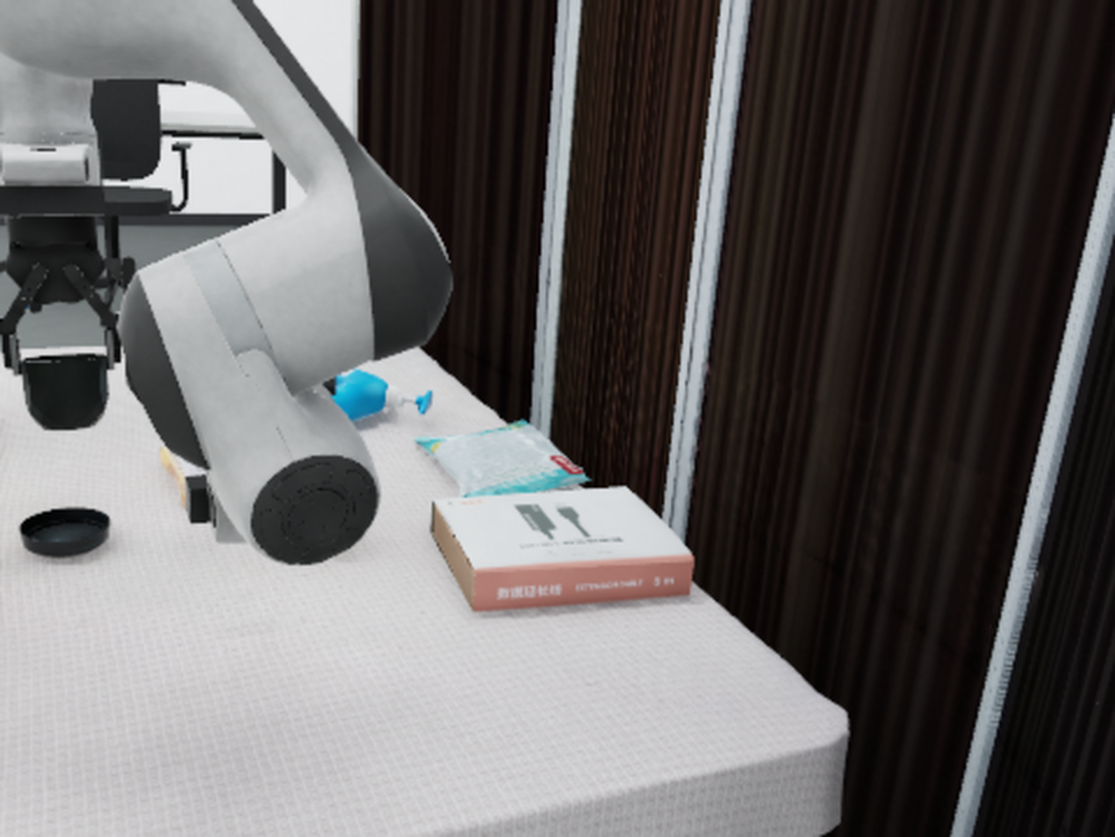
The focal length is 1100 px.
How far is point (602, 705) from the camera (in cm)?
86.9
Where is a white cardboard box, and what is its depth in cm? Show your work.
Pixel: (484, 559)
Edge pixels: (444, 556), (680, 540)
Apparent span = sqrt((680 - 444)**2 + (556 - 540)**2) = 237 px
Actual span ~ 23.0 cm
Depth = focal length * actual span / apparent span = 1100 * 23.0 / 237 = 106.8 cm
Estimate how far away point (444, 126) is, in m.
1.941
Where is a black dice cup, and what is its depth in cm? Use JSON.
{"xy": [61, 387], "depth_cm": 99.5}
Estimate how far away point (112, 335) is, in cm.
103.2
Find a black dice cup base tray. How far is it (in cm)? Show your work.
Pixel: (49, 531)
Edge pixels: (19, 532), (108, 532)
Apparent span = 108 - 19 = 89 px
Actual span ~ 8.8 cm
Depth = focal length * actual span / apparent span = 1100 * 8.8 / 89 = 108.8 cm
